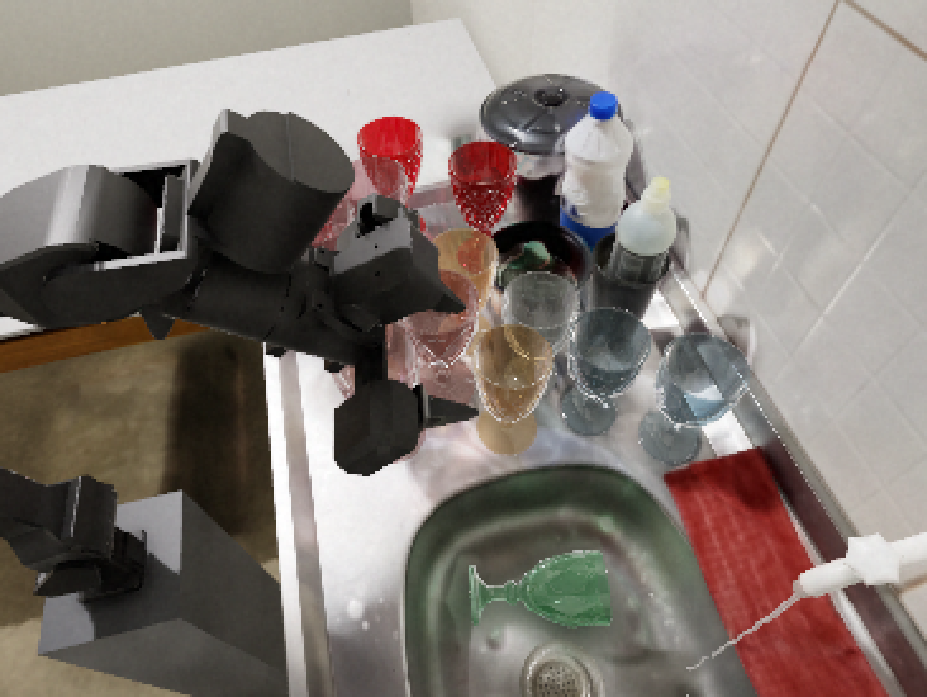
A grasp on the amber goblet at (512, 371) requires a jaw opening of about 2.5 inches.
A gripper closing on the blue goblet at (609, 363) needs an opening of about 2.8 inches.
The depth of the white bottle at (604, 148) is 26.5 inches.
